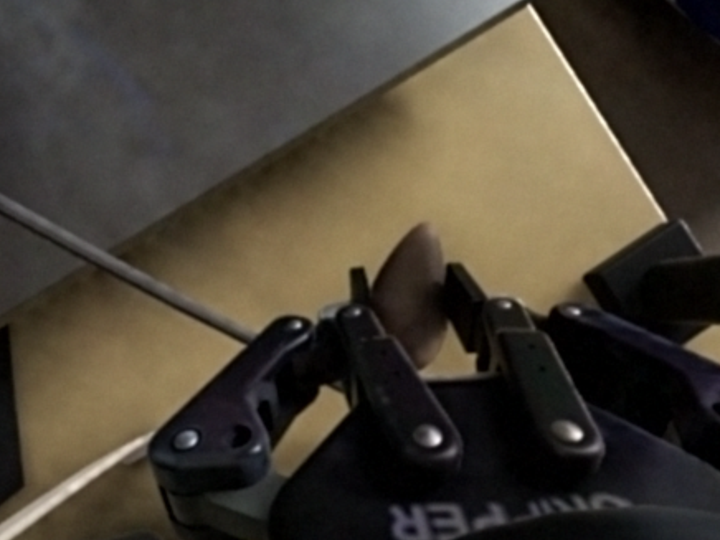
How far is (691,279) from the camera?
19.4 centimetres

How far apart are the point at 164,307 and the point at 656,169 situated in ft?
4.091

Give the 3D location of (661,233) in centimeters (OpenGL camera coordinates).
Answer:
(16.4, 1.7, -22.8)

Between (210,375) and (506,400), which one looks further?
(210,375)

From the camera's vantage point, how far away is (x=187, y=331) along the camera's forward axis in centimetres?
21.0

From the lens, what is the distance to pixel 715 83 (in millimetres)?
1110

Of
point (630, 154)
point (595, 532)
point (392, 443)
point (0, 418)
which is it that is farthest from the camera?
point (630, 154)

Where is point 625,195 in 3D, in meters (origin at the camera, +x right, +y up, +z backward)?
(0.153, 0.041, -0.243)

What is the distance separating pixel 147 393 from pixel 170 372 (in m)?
0.017

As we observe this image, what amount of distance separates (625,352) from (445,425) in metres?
0.063

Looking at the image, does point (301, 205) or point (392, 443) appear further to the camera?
point (301, 205)

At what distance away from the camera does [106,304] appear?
20.7 centimetres

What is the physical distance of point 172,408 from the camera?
0.205 metres

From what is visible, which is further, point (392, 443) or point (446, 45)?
point (446, 45)

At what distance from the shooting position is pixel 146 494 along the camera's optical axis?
20.0 centimetres

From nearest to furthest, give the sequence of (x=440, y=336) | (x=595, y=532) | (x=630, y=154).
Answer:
(x=595, y=532), (x=440, y=336), (x=630, y=154)

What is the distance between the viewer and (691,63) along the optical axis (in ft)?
3.637

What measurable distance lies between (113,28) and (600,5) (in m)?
1.291

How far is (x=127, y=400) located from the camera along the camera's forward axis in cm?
20.3

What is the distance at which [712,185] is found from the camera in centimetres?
108.4

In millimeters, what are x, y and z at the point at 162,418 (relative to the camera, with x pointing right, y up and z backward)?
(-109, -83, -204)

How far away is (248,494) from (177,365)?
0.156 meters

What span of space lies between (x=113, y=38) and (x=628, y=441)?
0.245 m
